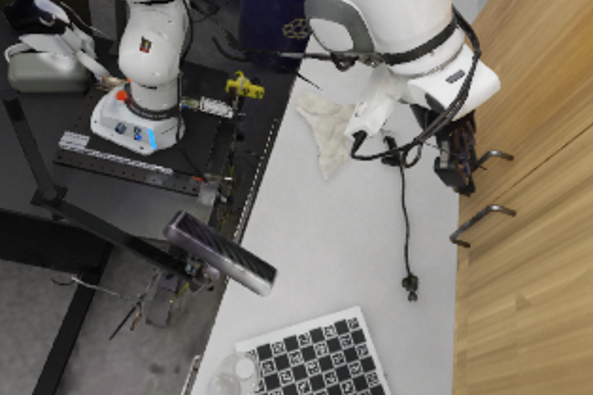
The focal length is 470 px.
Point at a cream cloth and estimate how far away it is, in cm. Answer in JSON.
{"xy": [333, 114], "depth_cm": 135.8}
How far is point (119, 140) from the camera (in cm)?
116.8
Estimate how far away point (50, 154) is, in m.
1.144
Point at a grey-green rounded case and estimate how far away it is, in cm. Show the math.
Position in the image: (29, 67)
Edges: (48, 34), (62, 92)
Size in the image = √((62 − 48)² + (92 − 34)²) = 60 px
Real size ≈ 15.5 cm
Distance = focal length × real size / size in the image = 470 × 15.5 / 60 = 121.4 cm
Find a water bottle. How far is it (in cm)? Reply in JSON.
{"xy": [223, 382], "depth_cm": 71.9}
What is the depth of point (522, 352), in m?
0.466
